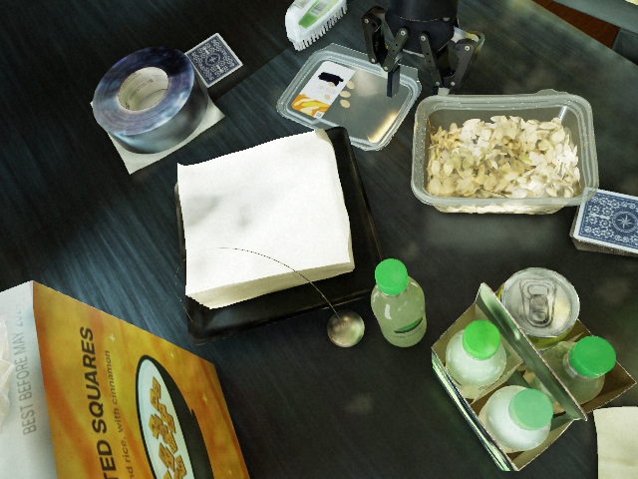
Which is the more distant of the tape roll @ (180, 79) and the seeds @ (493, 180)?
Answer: the tape roll
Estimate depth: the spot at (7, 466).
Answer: 10.3 in
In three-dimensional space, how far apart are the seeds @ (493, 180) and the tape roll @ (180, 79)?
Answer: 17.1 in
